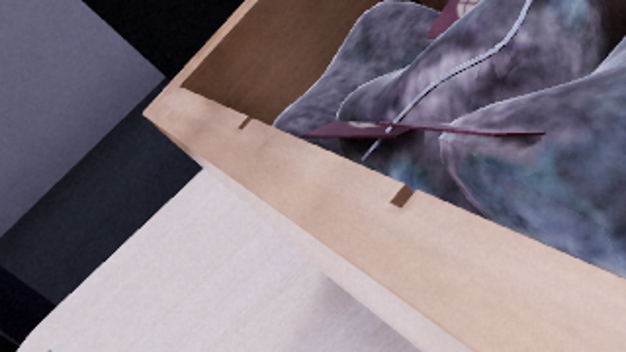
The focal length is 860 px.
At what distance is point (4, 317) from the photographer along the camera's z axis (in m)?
1.877

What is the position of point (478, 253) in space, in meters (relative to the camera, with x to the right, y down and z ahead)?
(0.016, 0.008, 0.085)

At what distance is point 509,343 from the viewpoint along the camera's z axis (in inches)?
2.89

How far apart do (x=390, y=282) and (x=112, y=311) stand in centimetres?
30.7

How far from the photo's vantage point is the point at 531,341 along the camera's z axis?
0.072m

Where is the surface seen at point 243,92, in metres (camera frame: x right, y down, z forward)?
(-0.019, -0.023, 0.237)

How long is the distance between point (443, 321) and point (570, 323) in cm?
1.5

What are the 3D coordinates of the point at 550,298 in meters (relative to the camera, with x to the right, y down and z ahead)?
(0.020, 0.010, 0.073)

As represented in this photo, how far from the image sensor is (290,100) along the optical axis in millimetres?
242

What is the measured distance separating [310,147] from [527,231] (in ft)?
0.125

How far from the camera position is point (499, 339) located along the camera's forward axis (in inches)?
2.94

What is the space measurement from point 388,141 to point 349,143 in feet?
0.038

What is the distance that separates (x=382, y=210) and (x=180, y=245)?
0.280 m

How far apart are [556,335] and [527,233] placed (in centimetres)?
4.4

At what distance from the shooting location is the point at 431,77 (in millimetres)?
149

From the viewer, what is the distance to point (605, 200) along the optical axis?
0.104 meters

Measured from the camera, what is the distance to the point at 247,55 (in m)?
0.235

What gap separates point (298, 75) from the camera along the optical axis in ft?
0.792
